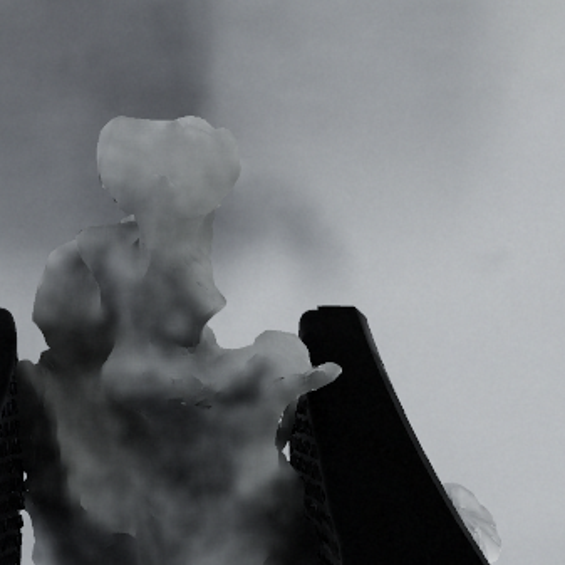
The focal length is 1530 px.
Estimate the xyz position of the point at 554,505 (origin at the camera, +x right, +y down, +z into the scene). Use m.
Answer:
(0.041, 0.033, 0.235)

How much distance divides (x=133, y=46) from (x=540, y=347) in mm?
75

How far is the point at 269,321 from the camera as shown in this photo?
197 millimetres

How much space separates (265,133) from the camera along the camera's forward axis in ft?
0.57

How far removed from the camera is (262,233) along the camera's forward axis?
185 mm

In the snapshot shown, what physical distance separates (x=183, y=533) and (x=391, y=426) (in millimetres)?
19

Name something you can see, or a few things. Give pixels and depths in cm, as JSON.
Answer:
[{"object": "white waste paper", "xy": [180, 528], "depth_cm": 12.6}]

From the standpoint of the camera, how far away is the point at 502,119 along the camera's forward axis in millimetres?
175

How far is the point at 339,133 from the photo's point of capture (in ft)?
0.57

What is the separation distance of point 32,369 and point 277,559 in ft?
0.09

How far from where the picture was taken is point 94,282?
13.0cm

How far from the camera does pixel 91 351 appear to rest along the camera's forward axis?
0.438 feet

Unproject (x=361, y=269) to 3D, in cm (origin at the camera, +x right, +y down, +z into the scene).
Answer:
(1.0, -0.2, 19.2)

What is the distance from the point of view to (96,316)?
128mm
